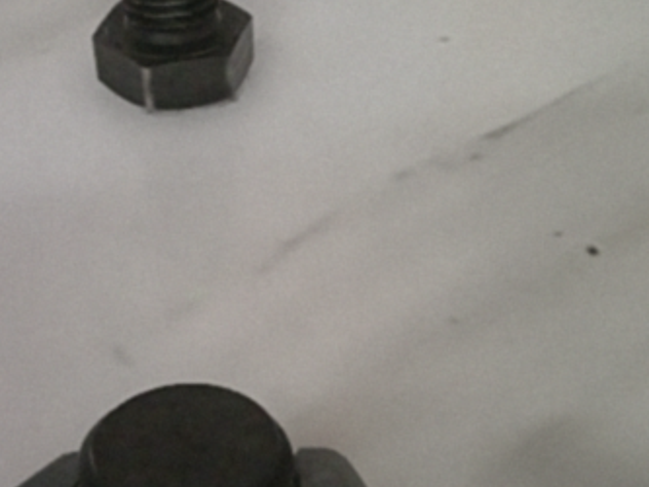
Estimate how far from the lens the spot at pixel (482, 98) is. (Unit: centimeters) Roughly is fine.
19 cm.
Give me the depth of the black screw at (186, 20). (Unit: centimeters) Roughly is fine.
18 cm.
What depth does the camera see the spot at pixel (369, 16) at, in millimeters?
212 mm.
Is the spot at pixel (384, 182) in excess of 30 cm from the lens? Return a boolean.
False
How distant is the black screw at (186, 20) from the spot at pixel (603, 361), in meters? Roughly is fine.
0.08 m.
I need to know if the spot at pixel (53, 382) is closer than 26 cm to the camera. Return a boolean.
True
